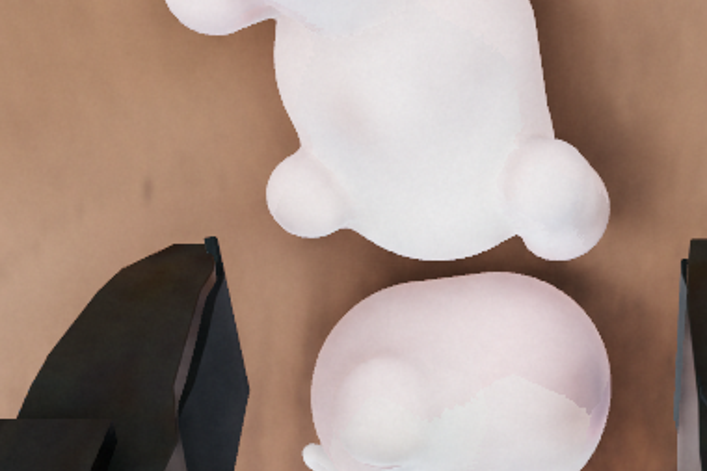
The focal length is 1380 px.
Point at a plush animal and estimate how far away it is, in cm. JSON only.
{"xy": [466, 123], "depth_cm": 14.8}
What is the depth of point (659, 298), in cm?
19.3
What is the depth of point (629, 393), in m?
0.202
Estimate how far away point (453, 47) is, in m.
0.144
